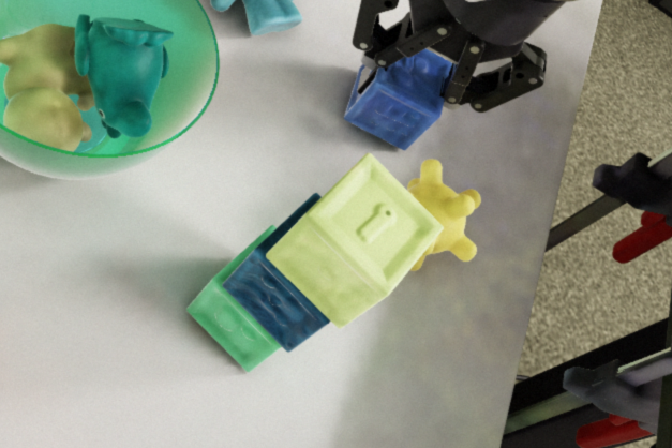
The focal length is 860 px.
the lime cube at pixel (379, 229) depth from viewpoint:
0.412 m
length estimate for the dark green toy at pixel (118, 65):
0.072 m
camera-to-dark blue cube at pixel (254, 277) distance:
0.456 m
